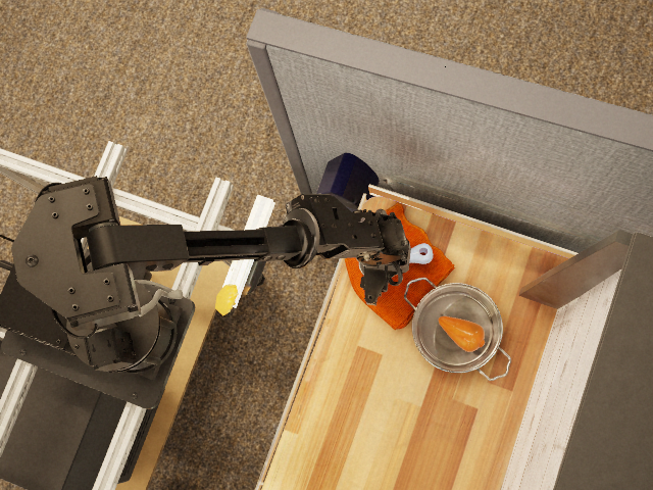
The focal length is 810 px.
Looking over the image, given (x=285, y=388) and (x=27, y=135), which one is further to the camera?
(x=27, y=135)

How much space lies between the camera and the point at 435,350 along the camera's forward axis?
2.991 feet

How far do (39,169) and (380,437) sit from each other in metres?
0.540

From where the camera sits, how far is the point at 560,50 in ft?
4.965

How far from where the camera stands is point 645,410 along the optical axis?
537 millimetres

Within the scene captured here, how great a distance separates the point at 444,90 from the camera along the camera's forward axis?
0.710 m

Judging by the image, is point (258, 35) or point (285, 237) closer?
point (285, 237)

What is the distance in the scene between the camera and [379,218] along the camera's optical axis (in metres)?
0.775

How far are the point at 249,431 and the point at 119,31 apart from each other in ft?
2.692

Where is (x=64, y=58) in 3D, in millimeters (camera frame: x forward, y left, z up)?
(1614, 520, 370)

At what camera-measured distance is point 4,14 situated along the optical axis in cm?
164.6

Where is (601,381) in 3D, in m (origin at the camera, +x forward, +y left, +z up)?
(0.543, -0.184, -0.091)

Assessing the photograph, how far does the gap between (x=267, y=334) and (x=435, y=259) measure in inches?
23.97

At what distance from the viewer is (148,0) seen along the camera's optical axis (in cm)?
161.9

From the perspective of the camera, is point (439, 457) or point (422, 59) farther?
point (439, 457)

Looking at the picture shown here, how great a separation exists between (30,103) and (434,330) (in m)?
1.054

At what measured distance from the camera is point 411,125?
79.8cm

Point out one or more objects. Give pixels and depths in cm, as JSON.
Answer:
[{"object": "carrot", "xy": [468, 330], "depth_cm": 88.2}, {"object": "silver metal pot", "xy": [431, 344], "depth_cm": 91.3}]
